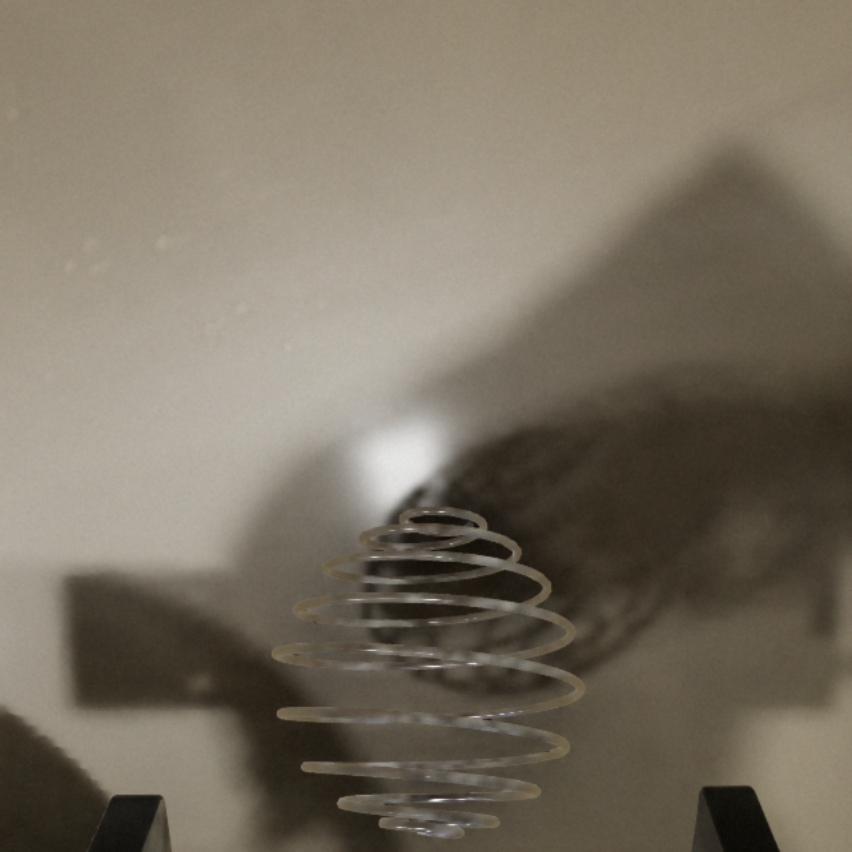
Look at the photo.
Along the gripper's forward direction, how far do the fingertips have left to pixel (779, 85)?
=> Roughly 6.4 centimetres
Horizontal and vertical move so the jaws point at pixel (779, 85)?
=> Right: 6.4 centimetres; up: 10.5 centimetres
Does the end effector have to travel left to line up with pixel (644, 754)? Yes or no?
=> No
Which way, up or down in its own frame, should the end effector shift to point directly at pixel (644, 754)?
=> Down
